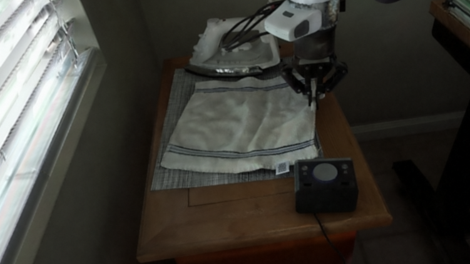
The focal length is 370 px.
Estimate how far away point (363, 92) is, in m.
1.529
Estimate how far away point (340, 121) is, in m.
0.794
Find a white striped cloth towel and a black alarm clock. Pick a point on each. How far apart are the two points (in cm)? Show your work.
White striped cloth towel: at (202, 141), depth: about 76.8 cm
Black alarm clock: at (316, 183), depth: about 58.5 cm
Offset across the image: about 23.0 cm
Depth offset = 76.8 - 58.5 = 18.3 cm
Total distance = sqrt(offset across the image^2 + depth offset^2) = sqrt(23.0^2 + 18.3^2) = 29.4 cm
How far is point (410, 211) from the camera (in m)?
1.389
